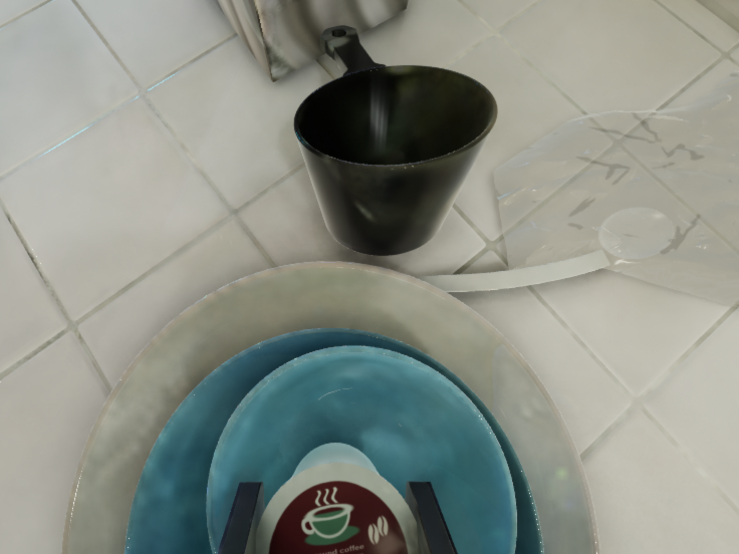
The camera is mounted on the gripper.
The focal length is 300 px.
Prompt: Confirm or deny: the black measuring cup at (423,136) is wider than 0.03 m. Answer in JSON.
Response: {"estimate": true}

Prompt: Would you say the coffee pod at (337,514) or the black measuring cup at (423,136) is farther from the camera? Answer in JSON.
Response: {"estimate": "black measuring cup"}

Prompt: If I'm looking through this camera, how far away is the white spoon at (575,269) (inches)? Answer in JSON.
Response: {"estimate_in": 6.5}

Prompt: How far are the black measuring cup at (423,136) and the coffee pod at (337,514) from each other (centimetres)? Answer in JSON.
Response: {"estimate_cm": 16.8}

